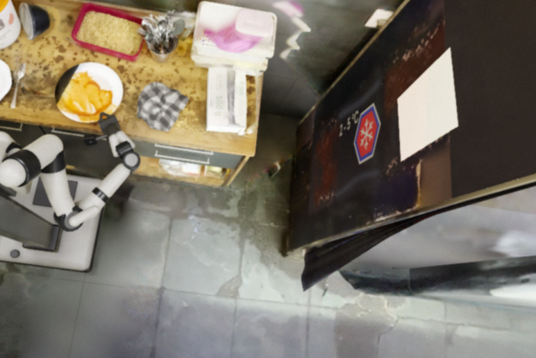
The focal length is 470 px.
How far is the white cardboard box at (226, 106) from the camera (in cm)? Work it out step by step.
Real size ≈ 25.8 cm
Opposite edges: (226, 68), (226, 131)
Apparent size = 131 - 68 = 63 px
Depth = focal length * real size / apparent size = 470 * 25.8 / 63 = 192.5 cm
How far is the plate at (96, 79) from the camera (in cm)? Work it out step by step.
Real size ≈ 26.4 cm
Opposite edges: (58, 107), (118, 77)
Apparent size = sqrt((118 - 58)^2 + (107 - 77)^2) = 67 px
Depth = focal length * real size / apparent size = 470 * 26.4 / 67 = 185.2 cm
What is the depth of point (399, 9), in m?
1.67
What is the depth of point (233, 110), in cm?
188.9
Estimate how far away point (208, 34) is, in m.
1.79
